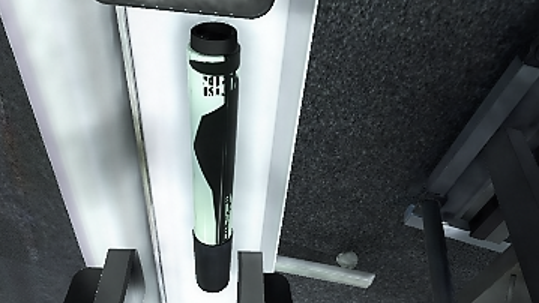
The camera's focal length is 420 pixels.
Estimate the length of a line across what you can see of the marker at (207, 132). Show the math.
True size ≈ 1.7 cm
Opposite edges: (190, 132), (237, 132)
Apparent size = 237 − 190 = 47 px
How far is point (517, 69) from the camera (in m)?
0.79
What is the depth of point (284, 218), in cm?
131.3
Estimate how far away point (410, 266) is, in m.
1.34
